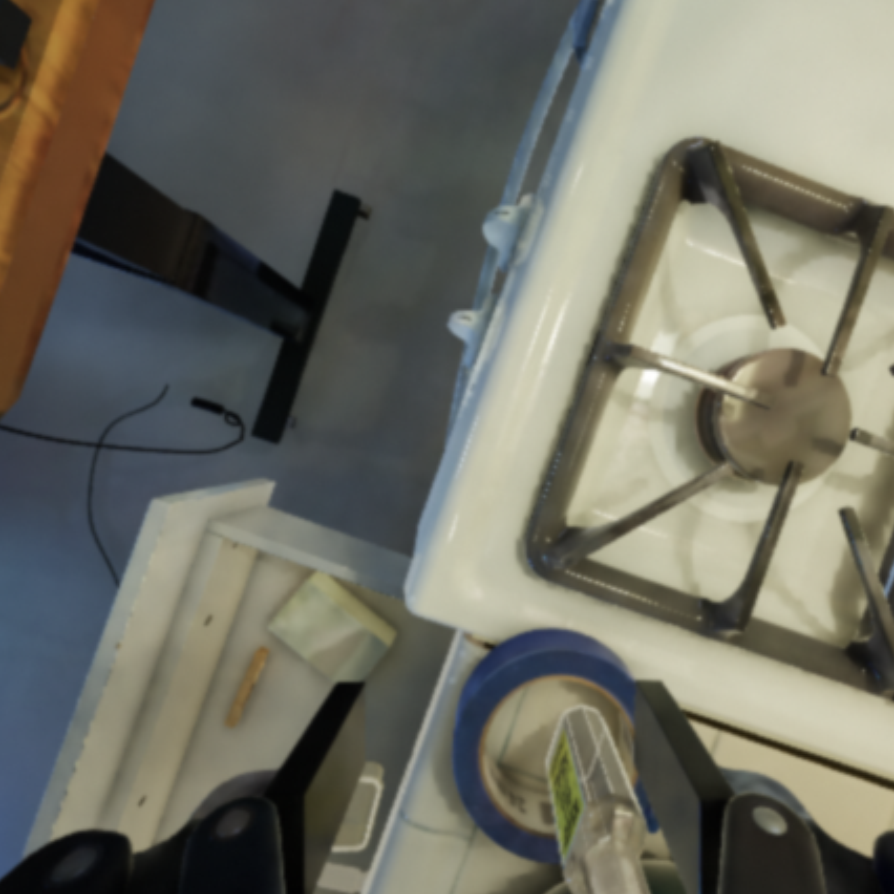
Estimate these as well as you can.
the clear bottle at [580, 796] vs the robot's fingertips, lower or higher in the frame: lower
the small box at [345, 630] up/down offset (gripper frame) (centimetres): 11 down
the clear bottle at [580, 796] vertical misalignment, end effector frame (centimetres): 9 down
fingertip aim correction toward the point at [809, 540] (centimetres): 20 right, then 0 up
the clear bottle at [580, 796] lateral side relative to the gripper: right
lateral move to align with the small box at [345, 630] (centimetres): 14 left
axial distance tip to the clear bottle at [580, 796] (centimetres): 8
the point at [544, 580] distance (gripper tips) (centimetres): 15
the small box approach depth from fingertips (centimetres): 28
